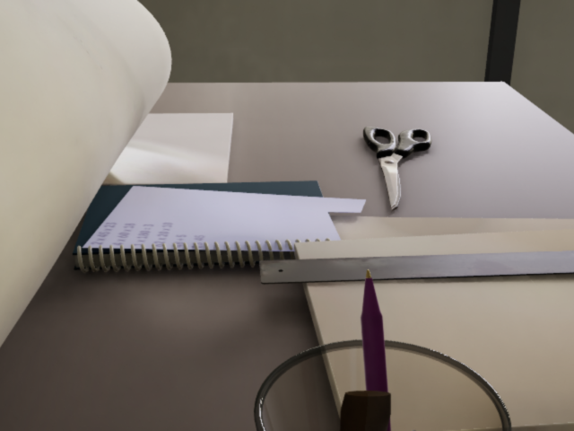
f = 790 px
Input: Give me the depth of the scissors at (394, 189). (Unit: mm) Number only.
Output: 775
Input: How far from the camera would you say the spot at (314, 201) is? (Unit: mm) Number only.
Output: 716
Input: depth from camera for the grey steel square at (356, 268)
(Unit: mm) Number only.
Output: 578
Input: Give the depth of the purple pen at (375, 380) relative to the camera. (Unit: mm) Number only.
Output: 301
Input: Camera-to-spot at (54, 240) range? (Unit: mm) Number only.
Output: 476
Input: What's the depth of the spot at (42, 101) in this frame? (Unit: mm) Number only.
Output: 454
